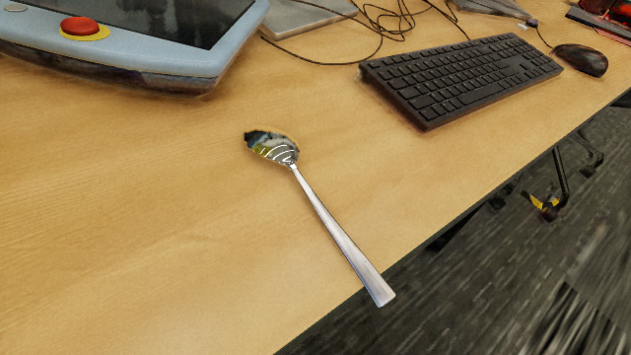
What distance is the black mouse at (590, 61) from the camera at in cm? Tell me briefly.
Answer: It's about 63.4 cm away.
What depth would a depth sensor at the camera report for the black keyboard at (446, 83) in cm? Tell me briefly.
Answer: About 42.7 cm.
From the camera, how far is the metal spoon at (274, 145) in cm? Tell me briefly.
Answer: Maybe 27.5 cm.
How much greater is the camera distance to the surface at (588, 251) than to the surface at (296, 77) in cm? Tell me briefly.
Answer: About 92.9 cm.
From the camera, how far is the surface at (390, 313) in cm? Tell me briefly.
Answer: Somewhere near 96.3 cm.
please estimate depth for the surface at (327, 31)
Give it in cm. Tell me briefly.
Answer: That's 50.9 cm.
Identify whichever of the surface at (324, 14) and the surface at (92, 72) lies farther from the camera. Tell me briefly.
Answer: The surface at (324, 14) is the farther one.
